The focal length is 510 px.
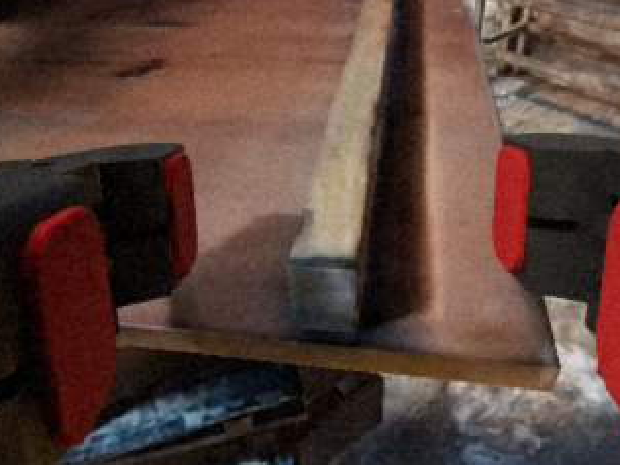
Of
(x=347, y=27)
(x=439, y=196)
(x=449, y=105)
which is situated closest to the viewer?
(x=439, y=196)

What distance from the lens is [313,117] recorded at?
27.9 cm

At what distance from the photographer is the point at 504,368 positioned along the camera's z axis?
0.507 ft

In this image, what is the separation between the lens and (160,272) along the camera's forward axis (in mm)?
137

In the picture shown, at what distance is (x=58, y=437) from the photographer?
7.2 cm

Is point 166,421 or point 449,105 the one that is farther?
point 166,421

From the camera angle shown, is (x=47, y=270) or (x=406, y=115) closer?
(x=47, y=270)

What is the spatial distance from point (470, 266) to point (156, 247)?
11.1 centimetres

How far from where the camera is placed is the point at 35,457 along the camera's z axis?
69 mm

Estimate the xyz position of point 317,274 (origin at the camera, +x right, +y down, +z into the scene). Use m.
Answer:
(0.002, 0.012, 0.149)

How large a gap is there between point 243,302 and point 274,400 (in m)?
0.299

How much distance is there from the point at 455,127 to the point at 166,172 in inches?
6.86

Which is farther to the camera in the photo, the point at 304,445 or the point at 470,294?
the point at 304,445

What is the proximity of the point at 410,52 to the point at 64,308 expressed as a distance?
319 millimetres

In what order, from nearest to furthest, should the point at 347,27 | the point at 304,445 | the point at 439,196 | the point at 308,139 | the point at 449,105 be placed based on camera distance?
the point at 439,196 → the point at 308,139 → the point at 449,105 → the point at 347,27 → the point at 304,445

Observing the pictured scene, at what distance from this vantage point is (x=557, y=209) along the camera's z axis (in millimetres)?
126

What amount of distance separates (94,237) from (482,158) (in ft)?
0.642

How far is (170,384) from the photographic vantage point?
0.484 metres

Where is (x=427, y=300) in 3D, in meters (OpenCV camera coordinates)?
(0.040, 0.023, 0.174)

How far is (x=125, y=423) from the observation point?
1.528 feet

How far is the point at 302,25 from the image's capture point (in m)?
0.397

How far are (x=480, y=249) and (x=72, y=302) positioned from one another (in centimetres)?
15.2

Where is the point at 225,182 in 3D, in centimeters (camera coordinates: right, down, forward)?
(-3.9, -2.3, 23.5)
